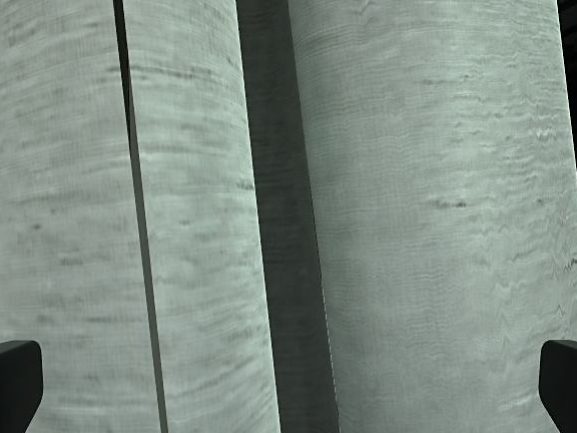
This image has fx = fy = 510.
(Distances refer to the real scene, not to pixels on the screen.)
Q1. what is distance between point x=185, y=322 and point x=218, y=89
A1. 6.5 centimetres

Q2. Has point x=24, y=28 got more than 20 centimetres of space between it and the camera? Return a boolean.
A2. false

Q3. Distance from camera: which is greater, point x=143, y=417 or point x=363, y=19?
A3. point x=363, y=19

